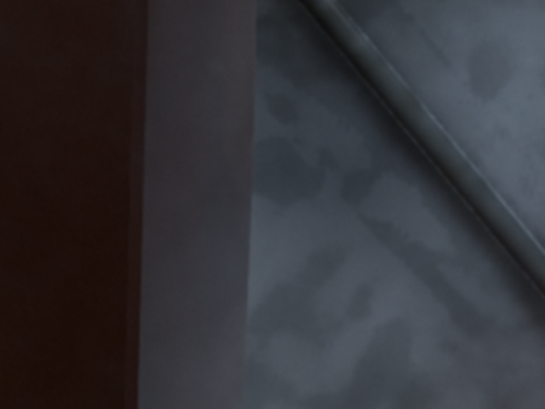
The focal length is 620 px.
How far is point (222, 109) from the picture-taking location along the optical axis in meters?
0.118

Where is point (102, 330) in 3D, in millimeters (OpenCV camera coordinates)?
(-15, 11, 57)

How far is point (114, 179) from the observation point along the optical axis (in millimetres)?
55

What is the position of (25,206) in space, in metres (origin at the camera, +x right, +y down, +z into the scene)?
(-0.022, 0.000, 0.055)

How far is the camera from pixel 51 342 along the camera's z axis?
2.24 inches

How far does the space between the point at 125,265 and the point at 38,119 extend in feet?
0.050

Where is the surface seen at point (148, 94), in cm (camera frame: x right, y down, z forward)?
(-1.1, -1.0, 5.5)

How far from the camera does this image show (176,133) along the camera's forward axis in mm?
71

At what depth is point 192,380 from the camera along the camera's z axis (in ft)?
0.312

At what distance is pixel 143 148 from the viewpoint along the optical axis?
55mm

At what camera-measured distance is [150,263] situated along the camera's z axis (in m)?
0.060

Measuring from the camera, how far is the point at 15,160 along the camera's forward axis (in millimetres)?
55

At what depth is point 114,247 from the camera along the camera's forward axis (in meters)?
0.056
